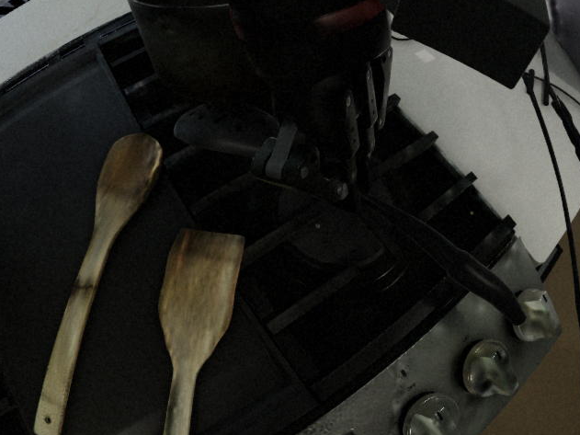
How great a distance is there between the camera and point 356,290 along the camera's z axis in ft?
1.061

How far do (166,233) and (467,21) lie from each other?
277 millimetres

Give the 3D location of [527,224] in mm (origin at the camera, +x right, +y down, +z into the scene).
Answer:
(268, 10, 341)

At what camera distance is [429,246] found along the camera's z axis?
0.240 m

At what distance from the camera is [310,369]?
0.881ft

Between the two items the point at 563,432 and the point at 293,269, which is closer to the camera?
the point at 293,269

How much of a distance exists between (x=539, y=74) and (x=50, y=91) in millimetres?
734

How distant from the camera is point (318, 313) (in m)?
0.319

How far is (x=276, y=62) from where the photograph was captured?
141mm

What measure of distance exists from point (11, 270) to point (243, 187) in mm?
244

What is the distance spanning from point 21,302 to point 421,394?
36.8 cm

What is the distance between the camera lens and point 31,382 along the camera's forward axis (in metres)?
0.230

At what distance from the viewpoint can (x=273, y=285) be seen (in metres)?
0.328

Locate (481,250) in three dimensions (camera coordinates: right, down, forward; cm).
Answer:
(17.6, 3.1, 29.5)

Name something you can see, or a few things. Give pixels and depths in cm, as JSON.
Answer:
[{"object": "light wooden spatula", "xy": [190, 344], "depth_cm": 25.2}, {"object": "wooden spoon", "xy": [125, 171], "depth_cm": 31.0}, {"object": "range knob", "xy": [488, 362], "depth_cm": 25.0}, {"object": "black slotted spoon", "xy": [478, 277], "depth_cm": 23.4}, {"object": "black stovetop grate", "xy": [247, 282], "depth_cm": 29.6}]

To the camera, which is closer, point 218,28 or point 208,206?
point 218,28

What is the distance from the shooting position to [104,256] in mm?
275

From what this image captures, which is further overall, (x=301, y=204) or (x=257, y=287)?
(x=301, y=204)
